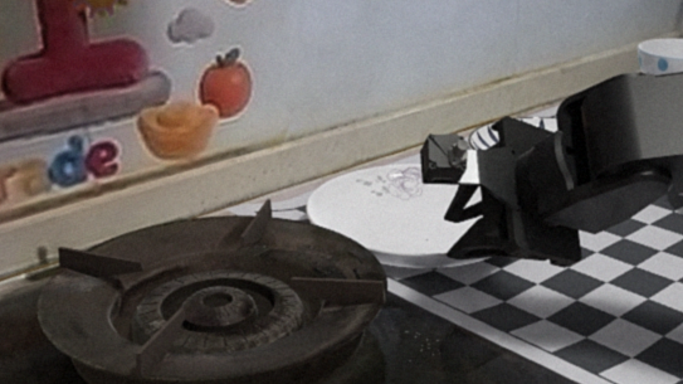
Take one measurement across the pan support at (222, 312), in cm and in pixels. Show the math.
Physical span ≈ 24.3 cm
Opposite edges: (59, 349), (386, 275)
Apparent span = √((386 − 59)² + (349 − 275)²) = 335 px
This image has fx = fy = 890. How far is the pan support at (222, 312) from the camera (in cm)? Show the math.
Depth = focal length × physical span / apparent span = 890 × 24.3 / 335 = 64.6 cm
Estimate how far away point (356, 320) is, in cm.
62.1
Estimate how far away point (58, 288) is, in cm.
66.7
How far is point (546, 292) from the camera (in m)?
0.744
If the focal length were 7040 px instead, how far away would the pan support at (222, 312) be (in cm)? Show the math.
Depth = focal length × physical span / apparent span = 7040 × 24.3 / 335 = 510.7 cm
